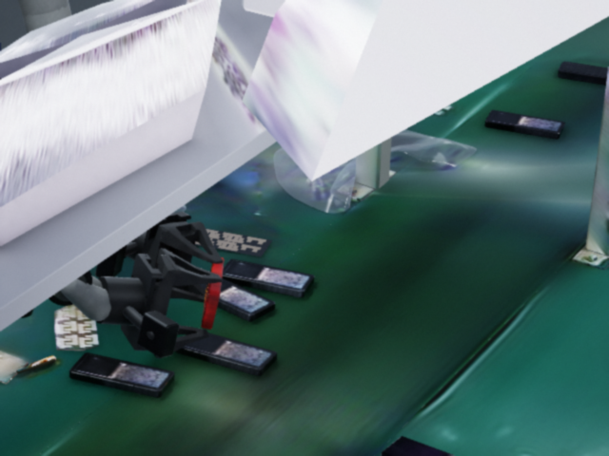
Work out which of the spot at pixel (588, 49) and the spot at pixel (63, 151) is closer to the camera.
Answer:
spot at pixel (63, 151)
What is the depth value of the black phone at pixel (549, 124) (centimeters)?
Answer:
334
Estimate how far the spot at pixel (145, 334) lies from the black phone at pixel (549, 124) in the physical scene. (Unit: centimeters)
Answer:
117
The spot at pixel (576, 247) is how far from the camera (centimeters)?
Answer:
298
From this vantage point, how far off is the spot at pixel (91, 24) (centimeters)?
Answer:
214
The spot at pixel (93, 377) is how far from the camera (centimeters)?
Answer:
256
